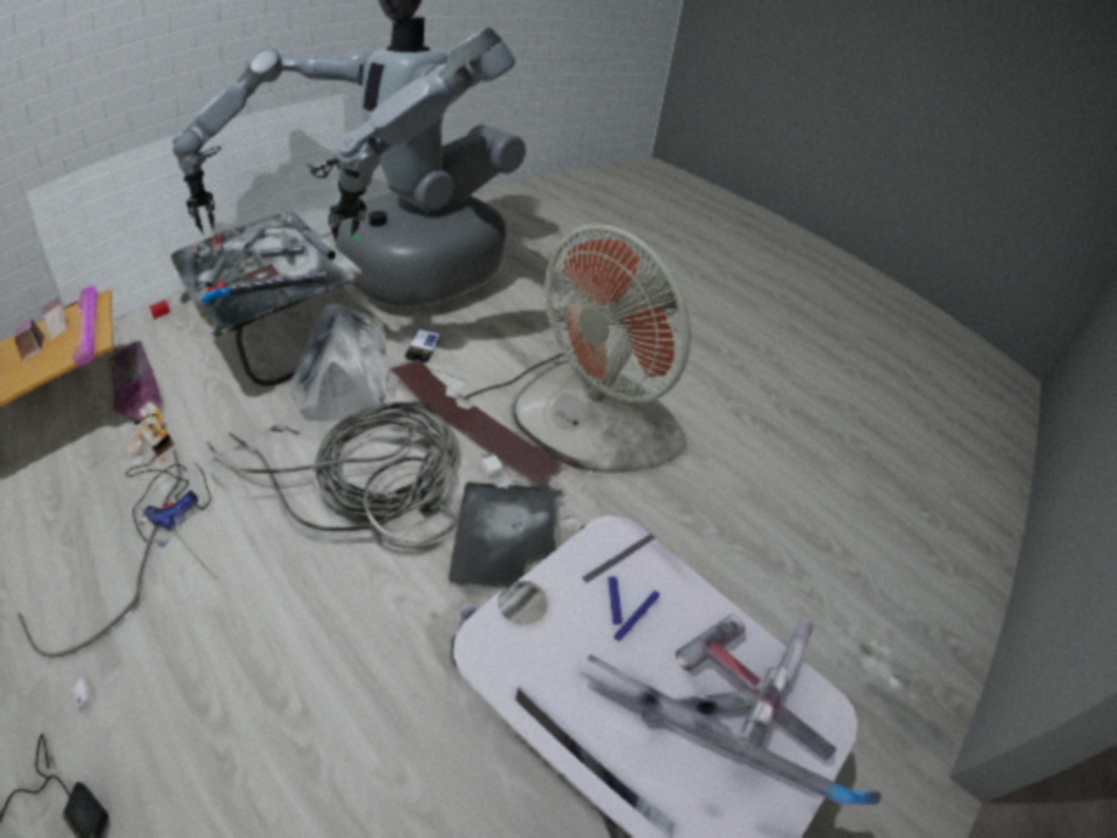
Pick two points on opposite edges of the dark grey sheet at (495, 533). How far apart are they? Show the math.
Actual size ~ 22.4 cm
Edges: (457, 529), (556, 541)
Size in pixels = sqrt((556 - 457)**2 + (541 - 529)**2) = 100 px
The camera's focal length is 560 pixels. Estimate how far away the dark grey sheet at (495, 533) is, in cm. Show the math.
Distance from the camera = focal length * actual size / size in pixels = 560 * 22.4 / 100 = 125.4 cm
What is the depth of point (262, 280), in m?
1.393
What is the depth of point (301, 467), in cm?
123.9
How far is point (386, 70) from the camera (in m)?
1.319
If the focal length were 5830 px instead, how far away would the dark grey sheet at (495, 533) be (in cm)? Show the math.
Distance from the camera = focal length * actual size / size in pixels = 5830 * 22.4 / 100 = 1305.9 cm
